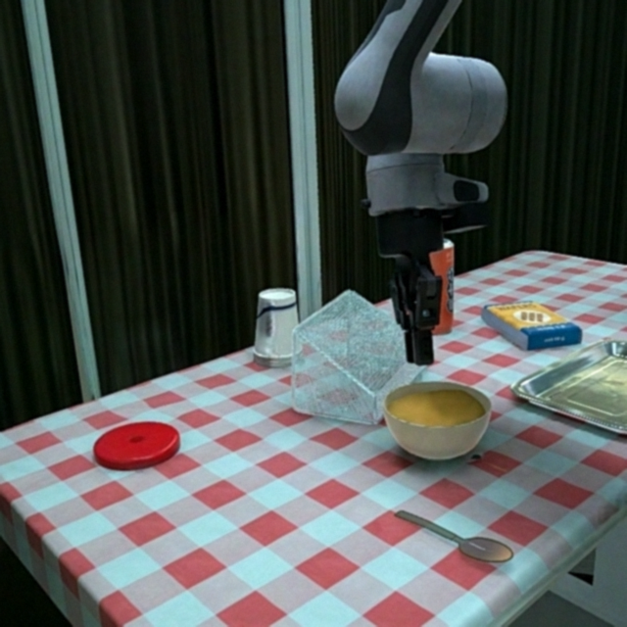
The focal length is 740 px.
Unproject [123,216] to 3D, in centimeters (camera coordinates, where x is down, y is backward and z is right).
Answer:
(-15.1, -114.8, -29.3)

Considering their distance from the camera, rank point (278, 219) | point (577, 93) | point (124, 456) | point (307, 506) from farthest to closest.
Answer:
point (577, 93)
point (278, 219)
point (124, 456)
point (307, 506)

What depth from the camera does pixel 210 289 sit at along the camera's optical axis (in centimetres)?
124.4

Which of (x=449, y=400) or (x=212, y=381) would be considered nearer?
(x=449, y=400)

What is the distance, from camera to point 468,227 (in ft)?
2.722

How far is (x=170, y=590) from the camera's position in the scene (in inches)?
24.33

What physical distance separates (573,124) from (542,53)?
0.200 m

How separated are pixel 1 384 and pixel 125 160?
376mm

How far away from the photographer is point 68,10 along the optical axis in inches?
40.89

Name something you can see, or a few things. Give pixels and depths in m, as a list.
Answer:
- white wire mesh basket (408,365): 0.983 m
- silver metal tray (572,390): 0.953 m
- cream-white bowl (429,437): 0.758 m
- spoon (477,551): 0.650 m
- red round lid (163,441): 0.842 m

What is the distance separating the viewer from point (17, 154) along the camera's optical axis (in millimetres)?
1014

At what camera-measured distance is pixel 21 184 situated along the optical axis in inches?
40.38

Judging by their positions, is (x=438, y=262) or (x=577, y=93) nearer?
(x=438, y=262)

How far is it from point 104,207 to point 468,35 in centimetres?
98.9

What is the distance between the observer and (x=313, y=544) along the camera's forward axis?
67.0cm

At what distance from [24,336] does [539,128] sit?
1321mm

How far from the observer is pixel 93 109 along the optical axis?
1088 millimetres

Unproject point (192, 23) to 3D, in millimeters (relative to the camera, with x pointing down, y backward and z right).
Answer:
(-438, -1118, -182)
